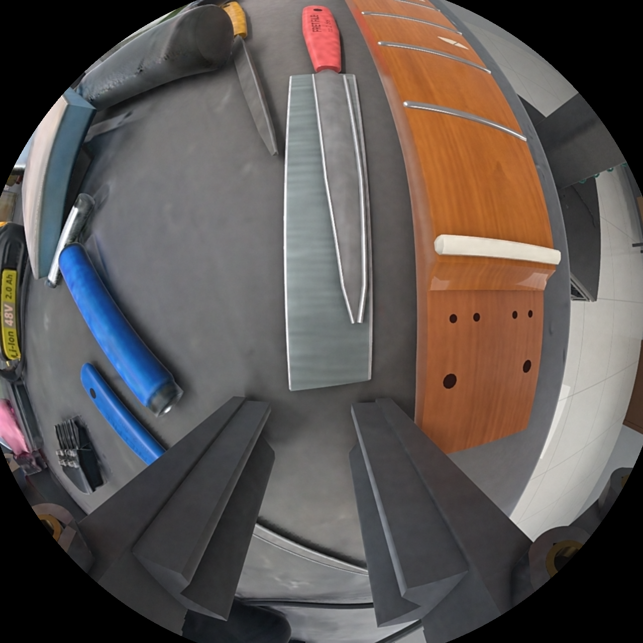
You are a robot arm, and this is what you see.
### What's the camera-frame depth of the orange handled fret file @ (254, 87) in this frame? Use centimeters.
The camera is 5.5 cm from the orange handled fret file @ (254, 87).

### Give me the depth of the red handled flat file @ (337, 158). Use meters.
0.059 m.

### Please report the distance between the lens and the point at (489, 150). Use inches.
1.5 in or so.

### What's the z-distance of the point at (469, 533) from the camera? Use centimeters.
Roughly 1.7 cm from the viewpoint.

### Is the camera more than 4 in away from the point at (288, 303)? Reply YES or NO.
NO.

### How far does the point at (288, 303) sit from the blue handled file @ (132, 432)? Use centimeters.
Roughly 8.6 cm in a straight line.

